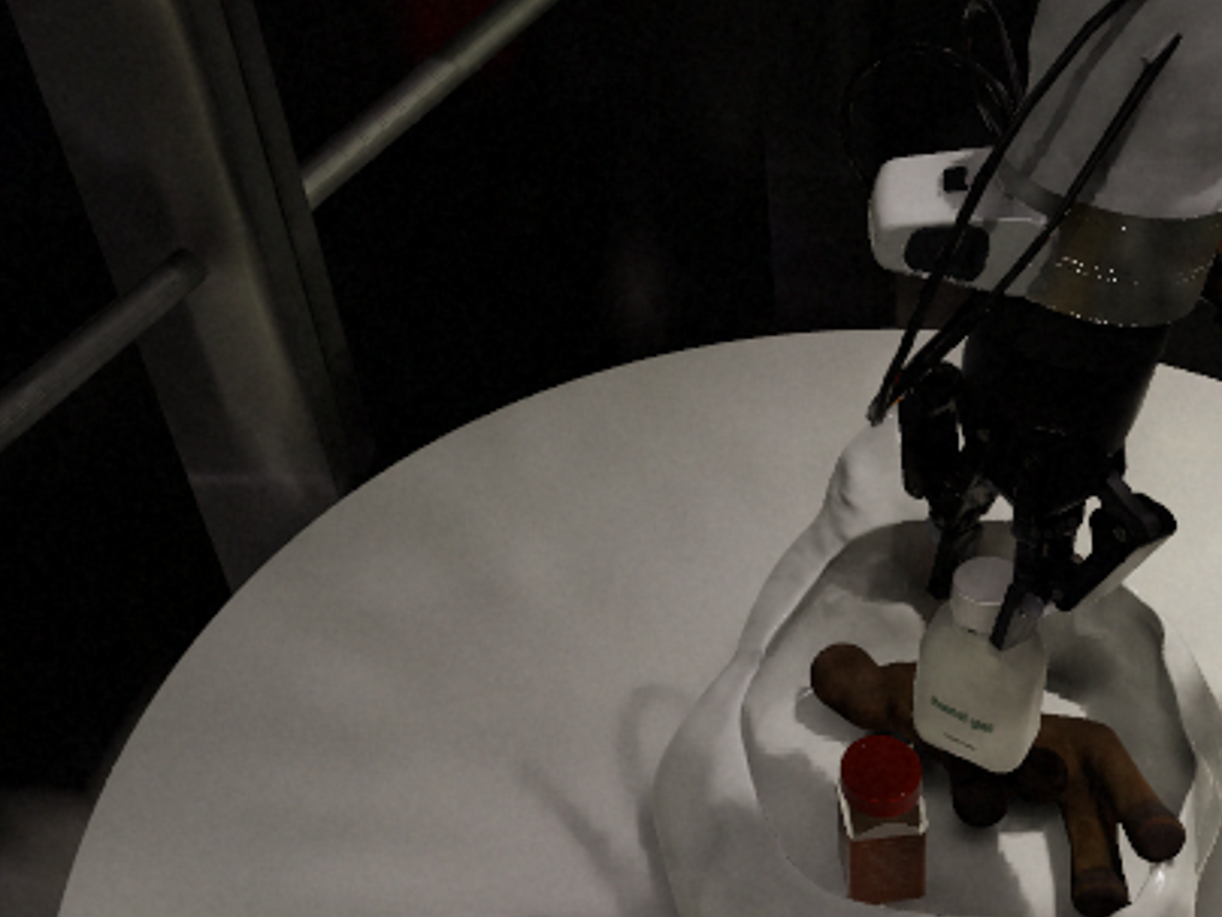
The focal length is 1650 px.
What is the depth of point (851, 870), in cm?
91.3
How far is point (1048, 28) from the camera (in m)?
0.598
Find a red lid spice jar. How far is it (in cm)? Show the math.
Position in the image: (878, 854)
Opposite edges: (837, 839), (925, 839)
Size in pixels = 925 - 837 = 88 px
Physical size ≈ 4.9 cm
Distance = focal length * physical size / size in pixels = 1650 * 4.9 / 88 = 91.9 cm
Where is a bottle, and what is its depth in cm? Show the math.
Position in the image: (999, 712)
Opposite edges: (917, 670), (1039, 708)
Size in pixels = sqrt((1039 - 917)^2 + (708 - 670)^2) = 128 px
Physical size ≈ 5.9 cm
Distance = focal length * physical size / size in pixels = 1650 * 5.9 / 128 = 76.1 cm
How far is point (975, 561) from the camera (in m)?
0.757
